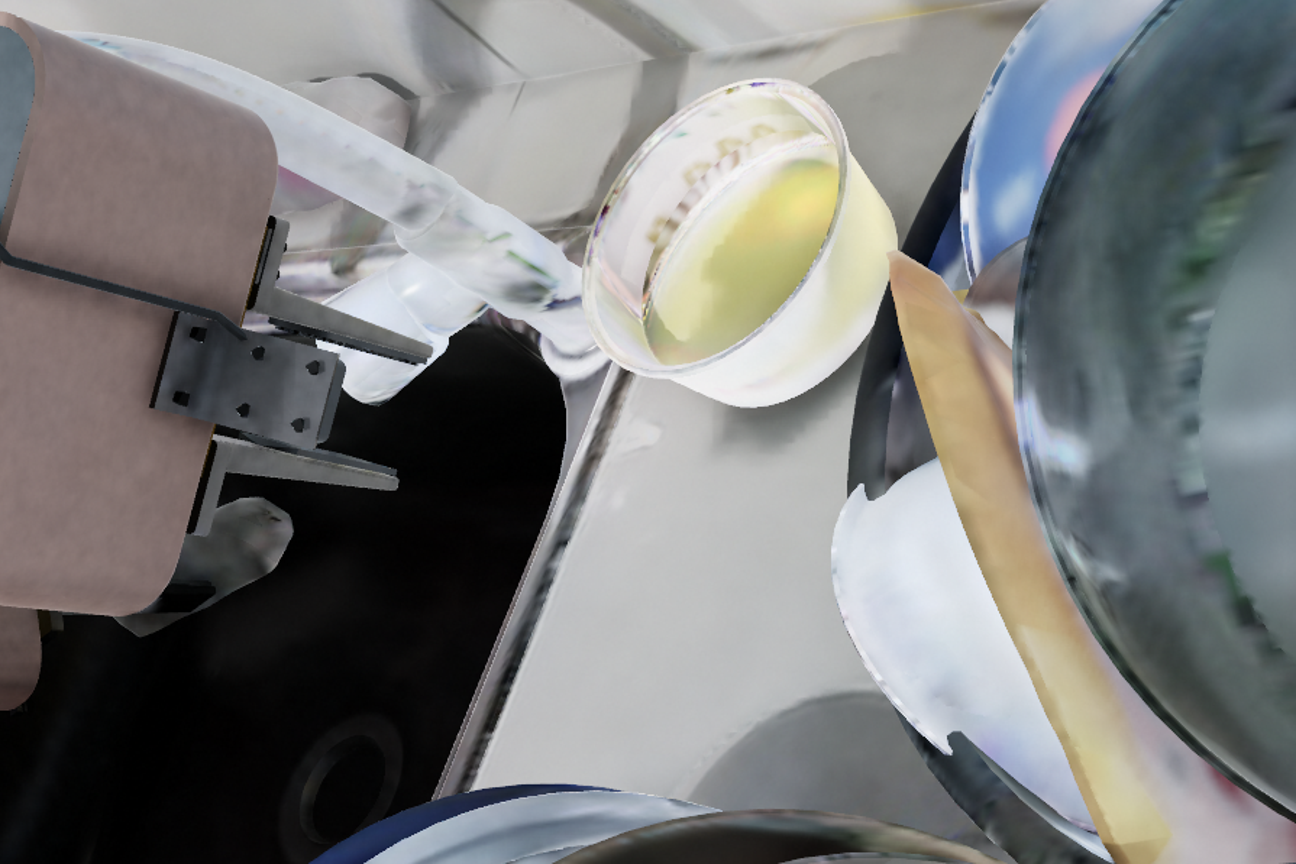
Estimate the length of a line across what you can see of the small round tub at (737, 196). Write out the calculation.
Actual size ≈ 11.2 cm
Opposite edges: (694, 390), (797, 82)
Size in the image = √((797 - 694)² + (390 - 82)²) = 325 px
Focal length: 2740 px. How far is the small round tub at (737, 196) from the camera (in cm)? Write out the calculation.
Distance from the camera = focal length · actual size / size in the image = 2740 · 11.2 / 325 = 94.4 cm
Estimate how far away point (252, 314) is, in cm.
120.6
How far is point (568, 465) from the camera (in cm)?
100.4
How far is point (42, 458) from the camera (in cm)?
70.9
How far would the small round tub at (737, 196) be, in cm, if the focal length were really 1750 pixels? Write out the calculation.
Distance from the camera = focal length · actual size / size in the image = 1750 · 11.2 / 325 = 60.3 cm
